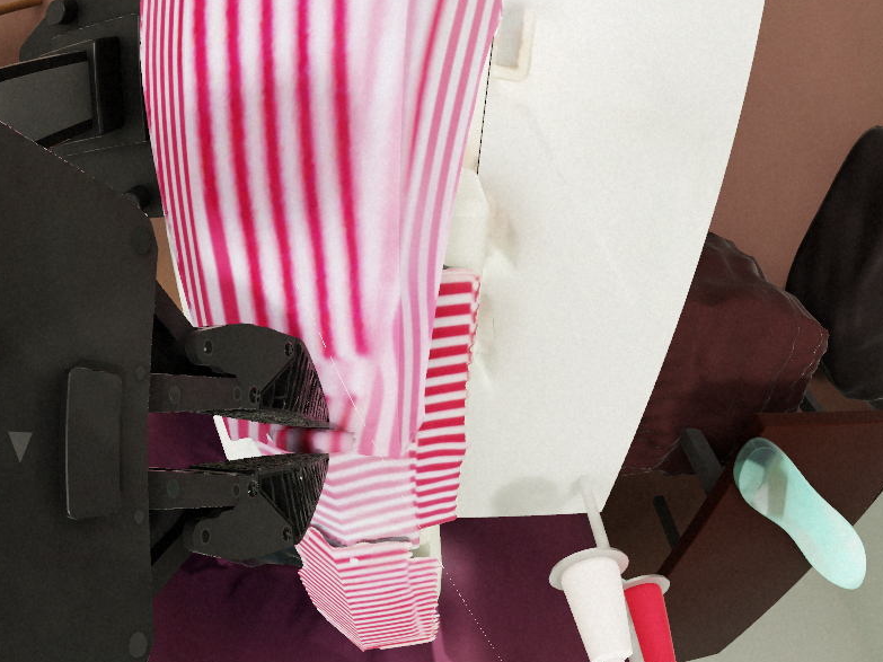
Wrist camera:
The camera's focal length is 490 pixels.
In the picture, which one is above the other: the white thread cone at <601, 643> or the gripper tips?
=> the gripper tips
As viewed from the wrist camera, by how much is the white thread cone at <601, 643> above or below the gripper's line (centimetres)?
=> 21.1 cm down
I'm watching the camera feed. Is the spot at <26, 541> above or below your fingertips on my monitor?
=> below
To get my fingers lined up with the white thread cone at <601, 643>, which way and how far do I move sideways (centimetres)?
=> 15.5 cm to the right
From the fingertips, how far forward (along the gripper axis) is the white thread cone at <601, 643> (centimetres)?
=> 28.3 cm
